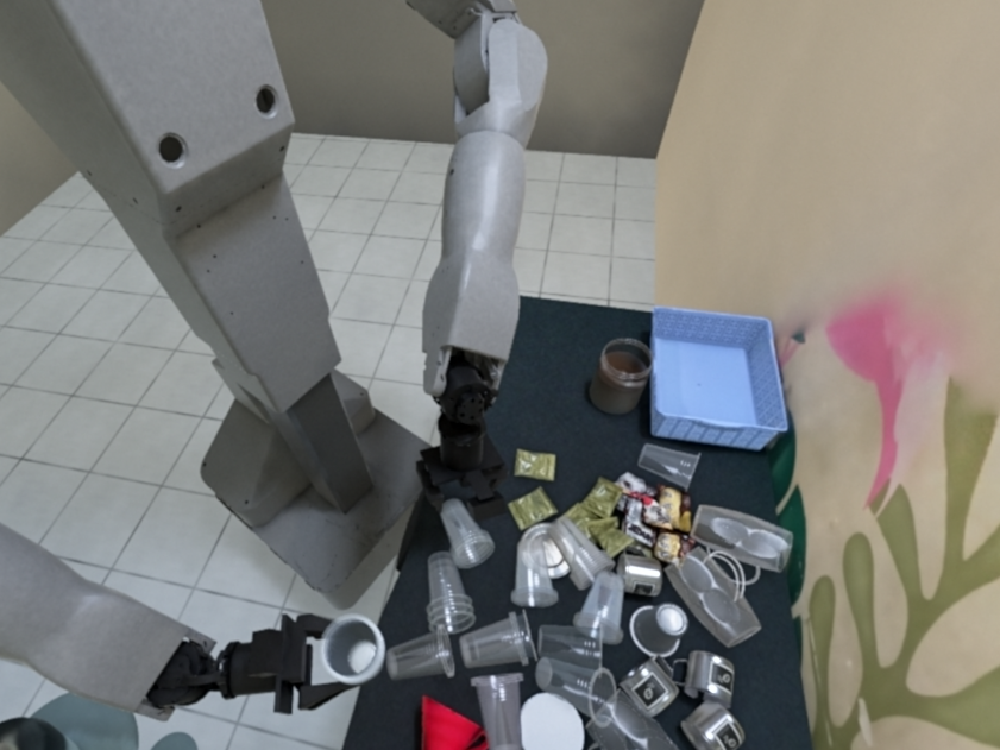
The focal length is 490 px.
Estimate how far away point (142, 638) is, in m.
0.524
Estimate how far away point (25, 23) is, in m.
0.423
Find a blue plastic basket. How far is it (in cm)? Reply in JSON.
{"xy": [696, 360], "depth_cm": 100.3}
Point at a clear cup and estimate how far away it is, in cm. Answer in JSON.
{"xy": [533, 575], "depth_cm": 72.7}
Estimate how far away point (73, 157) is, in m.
0.601
